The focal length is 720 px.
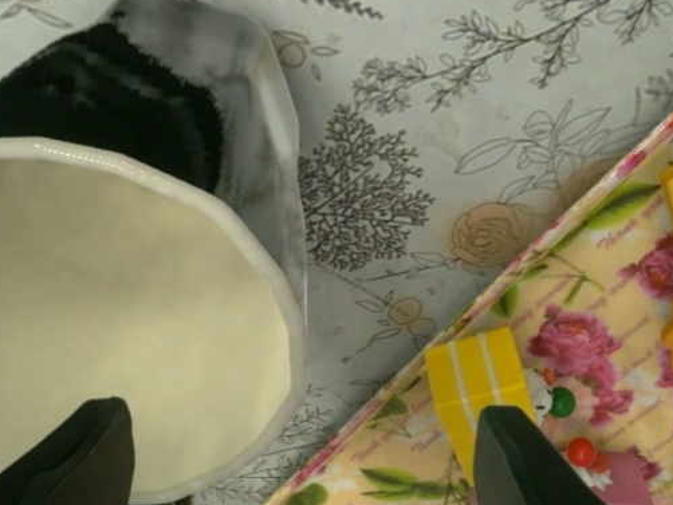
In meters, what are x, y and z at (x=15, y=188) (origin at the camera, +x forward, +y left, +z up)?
(0.178, 0.079, 0.016)

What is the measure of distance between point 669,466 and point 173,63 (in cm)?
27.3

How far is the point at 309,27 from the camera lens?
0.205 meters

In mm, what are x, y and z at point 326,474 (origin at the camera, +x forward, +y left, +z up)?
(310, 4, -96)

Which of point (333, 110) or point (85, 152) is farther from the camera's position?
point (333, 110)

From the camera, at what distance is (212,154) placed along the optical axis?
0.120m

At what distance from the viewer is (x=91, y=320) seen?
0.593 ft

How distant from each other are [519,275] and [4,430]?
157mm

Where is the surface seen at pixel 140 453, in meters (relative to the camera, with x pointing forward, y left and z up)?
(0.157, 0.043, -0.044)

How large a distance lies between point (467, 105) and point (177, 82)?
0.108 metres

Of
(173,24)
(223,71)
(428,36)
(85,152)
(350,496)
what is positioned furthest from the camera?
(350,496)

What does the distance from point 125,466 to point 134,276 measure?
9.6 cm

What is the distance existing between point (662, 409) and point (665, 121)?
137 mm

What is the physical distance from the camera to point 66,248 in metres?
0.189

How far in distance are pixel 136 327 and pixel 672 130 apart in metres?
0.159

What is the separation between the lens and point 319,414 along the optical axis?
0.961 feet

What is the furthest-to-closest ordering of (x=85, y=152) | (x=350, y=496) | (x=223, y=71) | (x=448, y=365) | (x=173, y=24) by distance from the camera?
(x=350, y=496) > (x=448, y=365) > (x=173, y=24) > (x=223, y=71) > (x=85, y=152)

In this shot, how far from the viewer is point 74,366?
171 millimetres

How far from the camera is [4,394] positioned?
0.159 m

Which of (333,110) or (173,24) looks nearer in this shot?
(173,24)

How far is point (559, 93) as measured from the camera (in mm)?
216

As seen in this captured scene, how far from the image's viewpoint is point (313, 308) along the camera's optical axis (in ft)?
0.860
